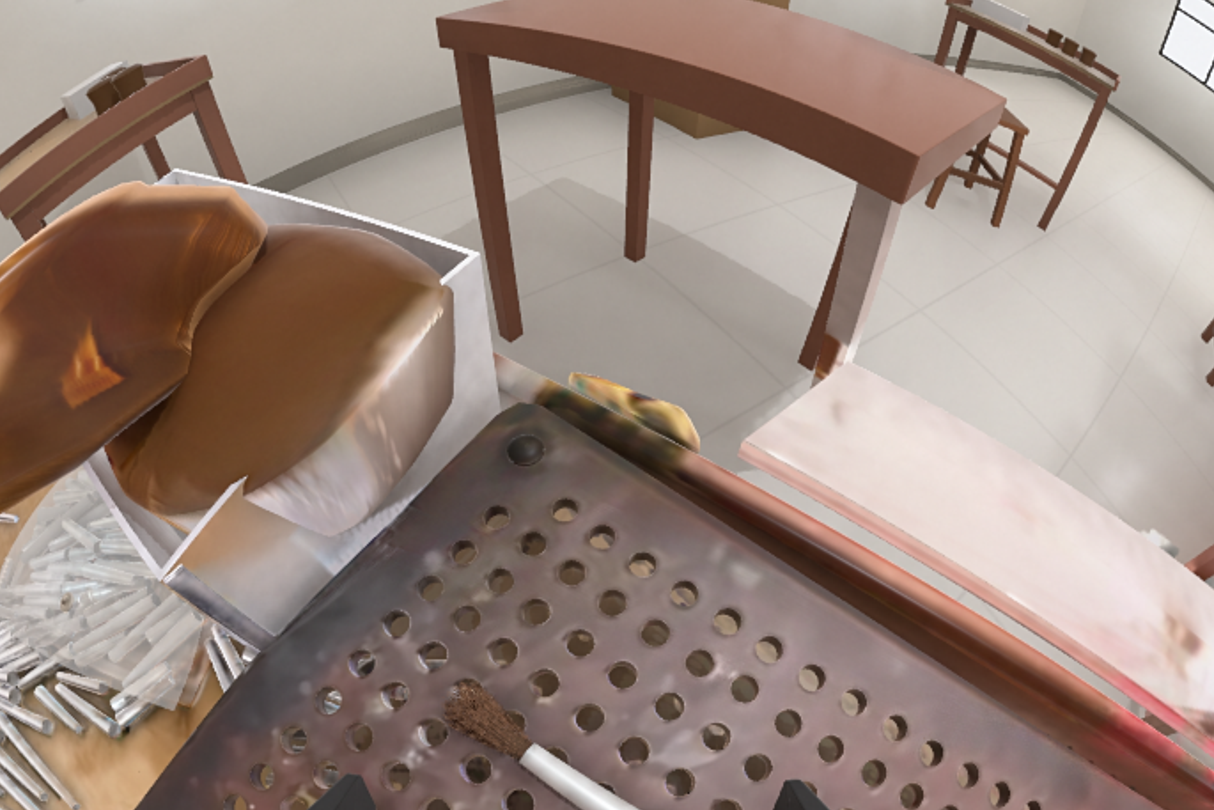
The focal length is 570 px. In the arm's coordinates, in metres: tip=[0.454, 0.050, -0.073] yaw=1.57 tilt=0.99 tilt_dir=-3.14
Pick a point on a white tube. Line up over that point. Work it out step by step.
White tube: at (601, 803)
Spot straight below the gripper: (575, 805)
Offset right in the picture: about 0.006 m
Offset up in the picture: about 0.000 m
Picture right, in the arm's axes = (cos(yaw), sin(yaw)) = (cos(1.57), sin(1.57)) = (0.001, 1.000)
Picture up, in the arm's axes = (-sin(yaw), cos(yaw)) = (-1.000, 0.001)
Move = offset right * picture right + offset up * picture up = 0.006 * (0.001, 1.000) + 0.000 * (-1.000, 0.001) = (0.000, 0.006) m
Target = tip + move = (0.454, 0.050) + (0.000, 0.006) = (0.454, 0.056) m
Distance to move = sqrt(0.000^2 + 0.006^2) = 0.006 m
Lined up before moving (within 0.02 m)? 0.006 < 0.02, so yes
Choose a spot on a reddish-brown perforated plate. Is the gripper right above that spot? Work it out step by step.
Reddish-brown perforated plate: at (607, 495)
Spot straight below the gripper: (575, 805)
Offset right in the picture: about 0.008 m
Offset up in the picture: about 0.086 m
Picture right, in the arm's axes = (cos(yaw), sin(yaw)) = (cos(1.57), sin(1.57)) = (0.001, 1.000)
Picture up, in the arm's axes = (-sin(yaw), cos(yaw)) = (-1.000, 0.001)
Move = offset right * picture right + offset up * picture up = 0.008 * (0.001, 1.000) + 0.086 * (-1.000, 0.001) = (-0.086, 0.008) m
Target = tip + move = (0.454, 0.050) + (-0.086, 0.008) = (0.368, 0.058) m
Distance to move = sqrt((-0.086)^2 + 0.008^2) = 0.086 m
Lined up (within 0.02 m)? 0.086 >= 0.02, so no
